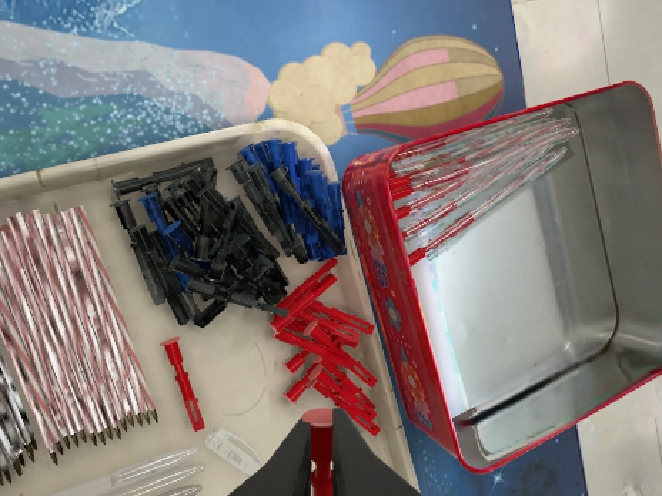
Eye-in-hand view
1. Does the black push button at (126, 213) lie left or right of the jaws? Answer in a sentence.
To line up with the black push button at (126, 213), the gripper must shift left.
2. Shift the hand to face the assembled red pen at (508, 191): how much over and up or down? I need it in inches. Answer in a sentence.
The sideways and vertical offset from the gripper's axis to the assembled red pen at (508, 191) is 4.8 in to the right and 0.9 in up.
3. Am I to the right of the red tin box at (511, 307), meaning I should slide left? True or false?
false
4. How much further along its pointing direction must the tool tip go to reach the level of the red tin box? I need it in inches. Answer in a sentence.
Looking down the gripper's axis, the fingertips are behind the red tin box by 7.8 in.
5. distance left right from fingers to the red pen component at (341, 379)? I need it in inches. Answer in a sentence.
Compared with the fingertips, the red pen component at (341, 379) sits off to the side by 0.3 in to the right.
